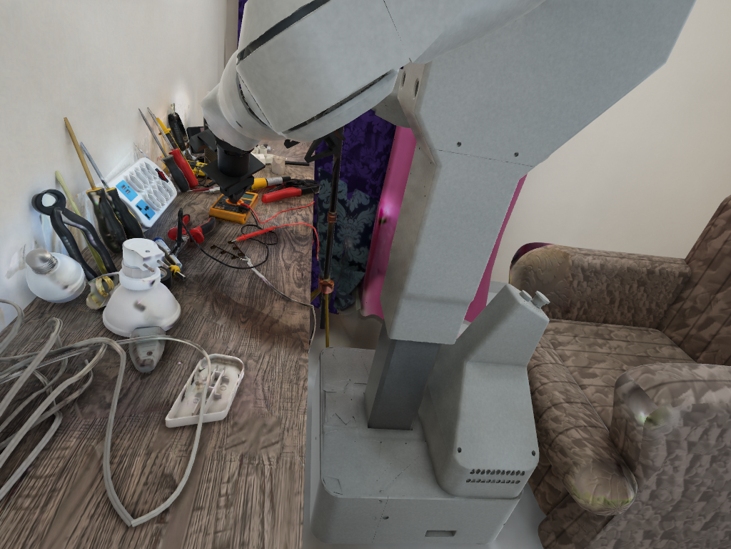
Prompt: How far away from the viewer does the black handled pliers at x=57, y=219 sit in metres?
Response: 0.535

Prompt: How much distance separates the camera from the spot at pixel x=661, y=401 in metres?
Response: 0.788

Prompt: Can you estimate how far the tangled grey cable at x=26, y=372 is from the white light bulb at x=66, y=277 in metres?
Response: 0.166

